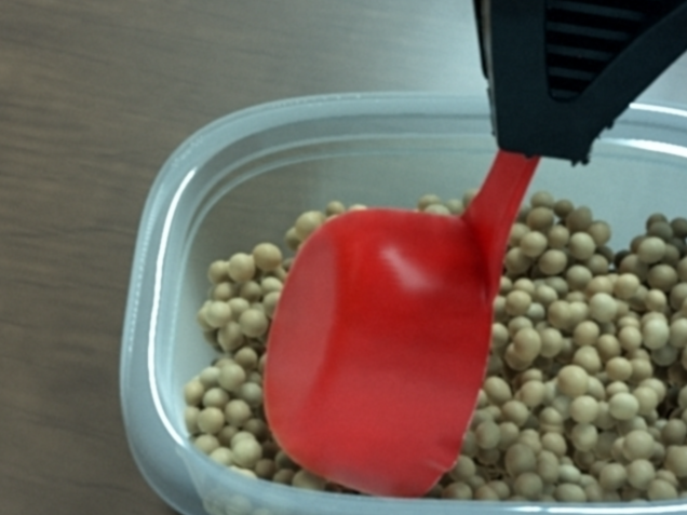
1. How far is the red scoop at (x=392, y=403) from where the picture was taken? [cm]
33.2
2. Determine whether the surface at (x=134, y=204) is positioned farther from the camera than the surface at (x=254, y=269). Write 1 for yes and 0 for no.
1
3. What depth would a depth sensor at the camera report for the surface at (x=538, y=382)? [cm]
37.2
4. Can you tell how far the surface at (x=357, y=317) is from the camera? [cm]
33.3
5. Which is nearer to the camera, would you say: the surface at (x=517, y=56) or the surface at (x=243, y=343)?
surface at (x=517, y=56)
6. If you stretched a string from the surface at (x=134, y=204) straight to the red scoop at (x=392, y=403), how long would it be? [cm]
16.0
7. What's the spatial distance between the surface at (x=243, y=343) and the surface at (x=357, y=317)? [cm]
6.9
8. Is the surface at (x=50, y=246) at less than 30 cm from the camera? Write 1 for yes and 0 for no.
0
